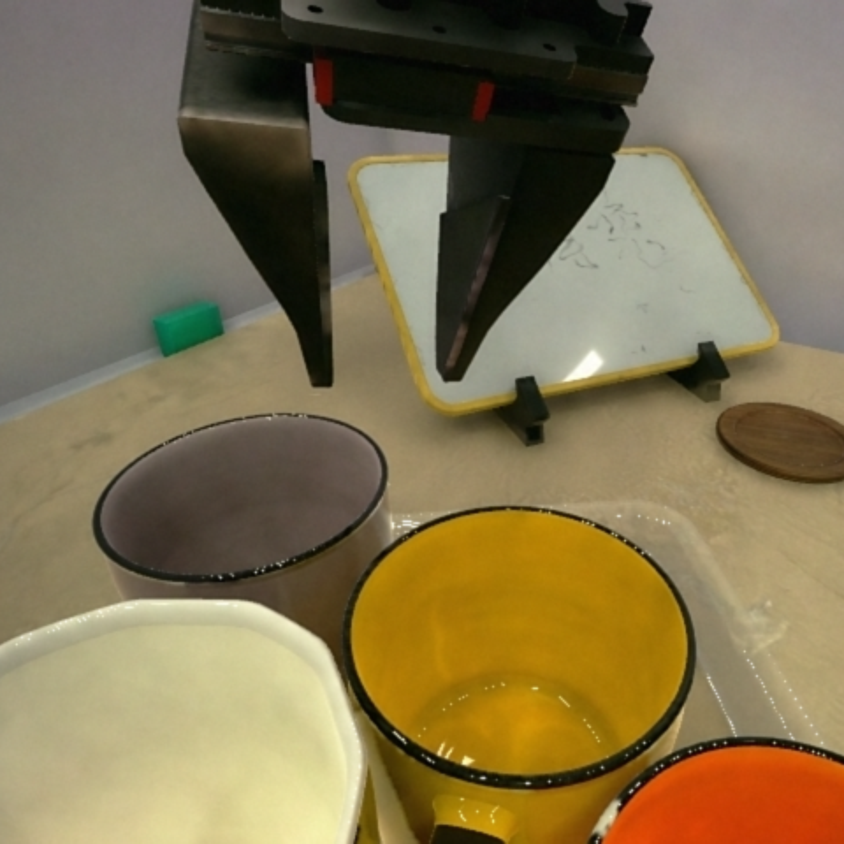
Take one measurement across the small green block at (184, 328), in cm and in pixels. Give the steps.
Physical size ≈ 5.1 cm
Opposite edges: (158, 338), (220, 316)
Apparent size = sqrt((220 - 158)^2 + (338 - 316)^2) = 66 px
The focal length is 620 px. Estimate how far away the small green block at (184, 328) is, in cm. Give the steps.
Depth = focal length * physical size / apparent size = 620 * 5.1 / 66 = 47.9 cm
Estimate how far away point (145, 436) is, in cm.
38.7
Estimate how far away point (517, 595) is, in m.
0.21
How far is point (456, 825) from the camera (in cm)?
12.2
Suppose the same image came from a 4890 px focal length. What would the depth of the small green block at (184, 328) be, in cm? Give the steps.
Depth = focal length * physical size / apparent size = 4890 * 5.1 / 66 = 377.9 cm
